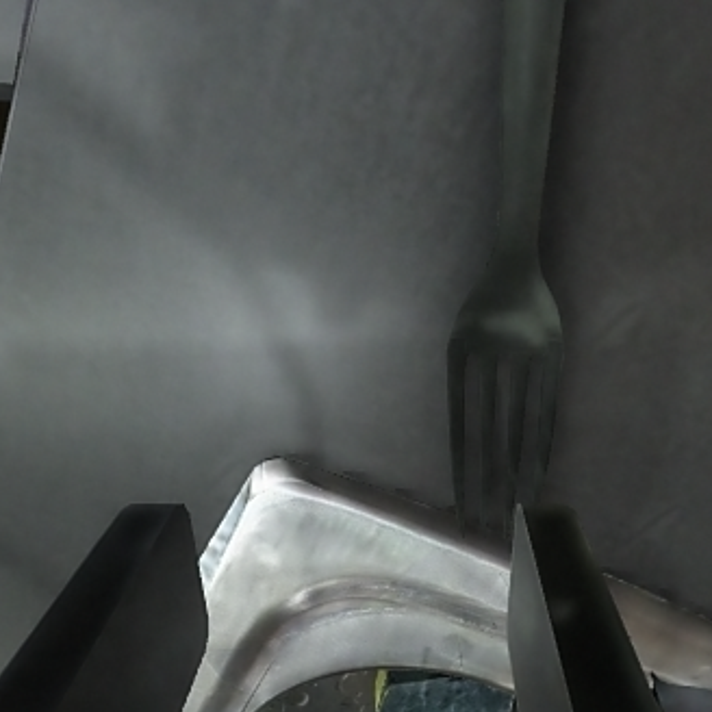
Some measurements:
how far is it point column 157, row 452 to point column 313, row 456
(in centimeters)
3.5 centimeters

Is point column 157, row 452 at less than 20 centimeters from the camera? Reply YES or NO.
YES

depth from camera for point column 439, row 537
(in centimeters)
14.8 centimeters

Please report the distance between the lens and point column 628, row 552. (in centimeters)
15.2 centimeters

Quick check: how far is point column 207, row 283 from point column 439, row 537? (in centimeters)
7.4 centimeters

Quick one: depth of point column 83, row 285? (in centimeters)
14.0 centimeters

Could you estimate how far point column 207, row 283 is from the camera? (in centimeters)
13.8 centimeters

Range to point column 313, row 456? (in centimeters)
14.9 centimeters

